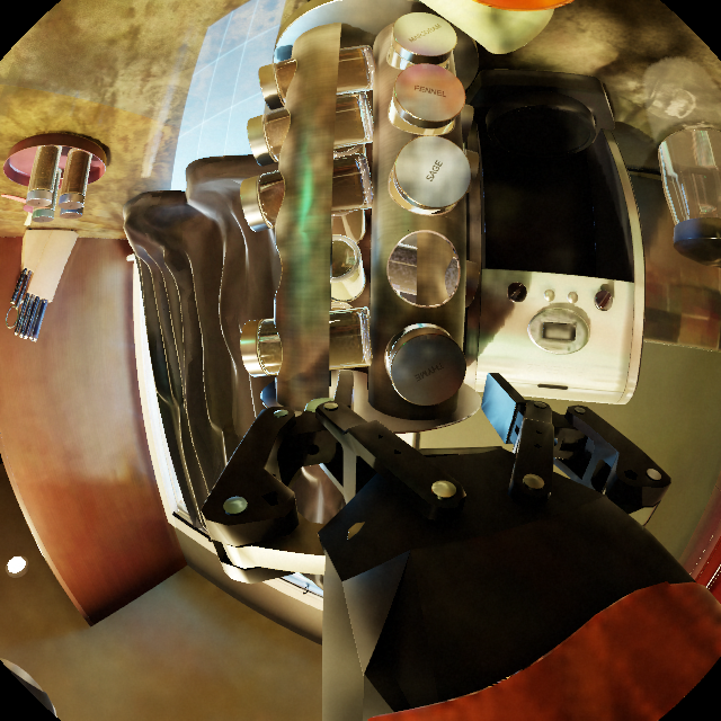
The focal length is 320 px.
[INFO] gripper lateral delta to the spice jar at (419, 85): Right: 0.4 centimeters.
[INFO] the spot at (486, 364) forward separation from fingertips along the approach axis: 12.1 centimeters.
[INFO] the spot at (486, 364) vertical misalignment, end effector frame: Down: 3.5 centimeters.
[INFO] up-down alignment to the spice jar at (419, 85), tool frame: Up: 17.5 centimeters.
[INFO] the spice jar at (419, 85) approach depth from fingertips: 3.0 centimeters.
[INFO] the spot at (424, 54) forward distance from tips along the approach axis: 4.0 centimeters.
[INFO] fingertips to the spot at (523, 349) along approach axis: 11.0 centimeters.
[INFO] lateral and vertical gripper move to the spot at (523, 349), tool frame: Right: 12.5 centimeters, down: 1.7 centimeters.
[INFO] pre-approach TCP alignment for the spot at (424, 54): Right: 1.0 centimeters, up: 20.7 centimeters.
